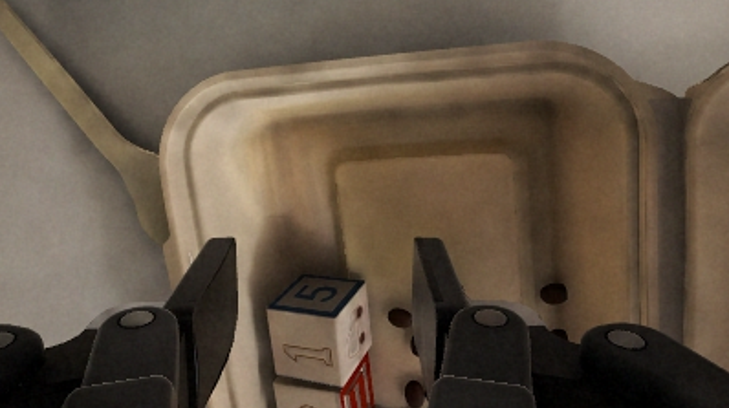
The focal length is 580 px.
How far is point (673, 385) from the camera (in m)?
0.07
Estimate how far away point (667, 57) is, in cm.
19.4
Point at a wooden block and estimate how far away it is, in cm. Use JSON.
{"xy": [330, 335], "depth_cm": 21.2}
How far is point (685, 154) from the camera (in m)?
0.16
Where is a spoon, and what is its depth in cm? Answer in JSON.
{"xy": [112, 147], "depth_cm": 24.7}
